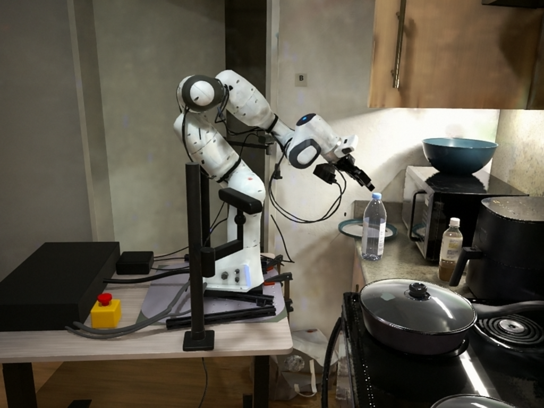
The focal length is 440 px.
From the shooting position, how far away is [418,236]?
1.680 metres

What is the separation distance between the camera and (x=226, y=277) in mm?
1436

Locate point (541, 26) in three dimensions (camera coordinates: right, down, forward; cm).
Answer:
(64.2, -42.3, 104.0)

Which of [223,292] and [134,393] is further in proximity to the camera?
[134,393]

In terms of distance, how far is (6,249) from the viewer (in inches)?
90.76

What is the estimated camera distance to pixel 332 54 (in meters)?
1.901

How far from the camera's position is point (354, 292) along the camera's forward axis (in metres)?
1.254

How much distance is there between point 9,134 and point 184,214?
103.9 centimetres

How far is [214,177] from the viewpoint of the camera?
1409mm

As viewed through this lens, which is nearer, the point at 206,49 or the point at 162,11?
the point at 162,11

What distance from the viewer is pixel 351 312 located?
1148 mm

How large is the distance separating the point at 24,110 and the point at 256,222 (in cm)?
140.2

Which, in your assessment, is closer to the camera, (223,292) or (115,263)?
(223,292)

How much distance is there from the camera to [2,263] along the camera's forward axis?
2.331 metres

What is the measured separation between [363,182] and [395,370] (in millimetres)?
689

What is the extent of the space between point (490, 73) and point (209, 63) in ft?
6.210

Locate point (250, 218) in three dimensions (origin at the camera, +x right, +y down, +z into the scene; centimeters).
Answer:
(-6.9, 4.5, 139.2)
